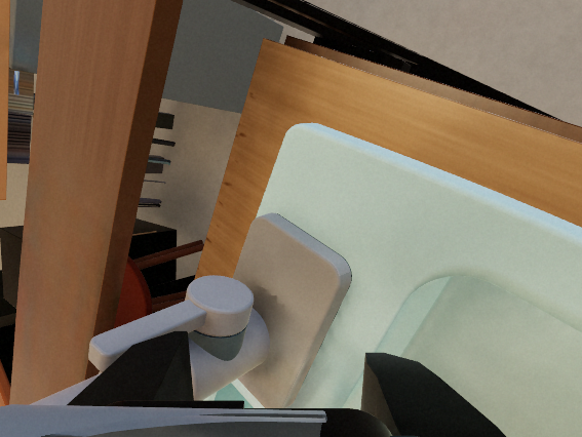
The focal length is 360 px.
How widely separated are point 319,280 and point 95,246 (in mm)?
170

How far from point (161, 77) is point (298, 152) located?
10.1cm

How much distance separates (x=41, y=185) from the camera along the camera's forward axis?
0.920ft

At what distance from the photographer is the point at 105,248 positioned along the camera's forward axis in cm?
22.7

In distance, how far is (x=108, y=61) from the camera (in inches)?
8.04

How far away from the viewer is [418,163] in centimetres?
12.4

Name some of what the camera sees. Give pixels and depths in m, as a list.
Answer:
- gray faucet [310, 271]: 0.138 m

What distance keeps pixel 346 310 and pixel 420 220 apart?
4.6 centimetres

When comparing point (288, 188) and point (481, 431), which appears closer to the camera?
point (481, 431)

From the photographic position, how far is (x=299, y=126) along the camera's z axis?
145 millimetres

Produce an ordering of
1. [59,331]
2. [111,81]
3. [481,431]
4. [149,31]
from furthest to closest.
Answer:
[59,331] > [111,81] > [149,31] > [481,431]

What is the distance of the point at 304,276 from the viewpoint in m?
0.140

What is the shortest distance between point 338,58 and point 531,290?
0.613 feet

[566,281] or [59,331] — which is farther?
[59,331]

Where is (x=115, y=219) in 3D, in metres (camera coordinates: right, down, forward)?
(-0.106, 0.000, 0.218)

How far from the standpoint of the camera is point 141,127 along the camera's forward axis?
0.201 m

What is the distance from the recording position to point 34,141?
0.922 feet

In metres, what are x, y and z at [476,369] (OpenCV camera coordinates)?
(0.087, 0.071, 0.168)
